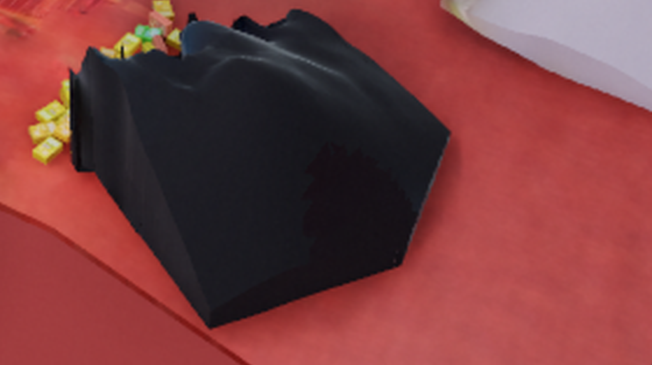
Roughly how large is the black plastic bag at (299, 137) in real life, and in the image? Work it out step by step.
Physical size ~ 30.3 cm
Edge pixels: (114, 200), (416, 98)
Apparent size = sqrt((416 - 114)**2 + (200 - 98)**2) = 319 px
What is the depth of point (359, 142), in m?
1.81
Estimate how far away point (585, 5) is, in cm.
197.6
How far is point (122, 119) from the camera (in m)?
1.82
